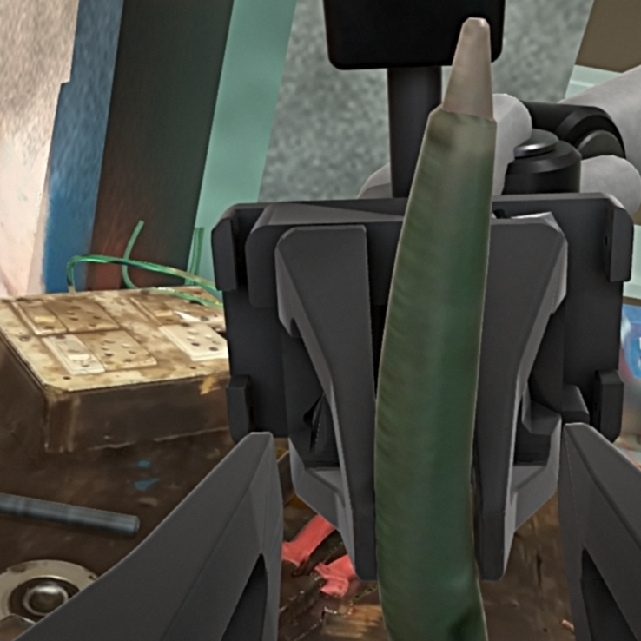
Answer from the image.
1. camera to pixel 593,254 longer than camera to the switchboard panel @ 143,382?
no
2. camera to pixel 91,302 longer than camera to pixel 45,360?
yes
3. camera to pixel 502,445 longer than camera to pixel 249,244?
no
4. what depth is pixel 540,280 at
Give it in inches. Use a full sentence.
Pixel 540,280 has a depth from the camera of 7 inches.
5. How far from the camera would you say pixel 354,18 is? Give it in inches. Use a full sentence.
Pixel 354,18 has a depth from the camera of 8 inches.
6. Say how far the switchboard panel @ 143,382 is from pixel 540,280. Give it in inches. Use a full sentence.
The vector from the switchboard panel @ 143,382 to pixel 540,280 has a length of 17 inches.
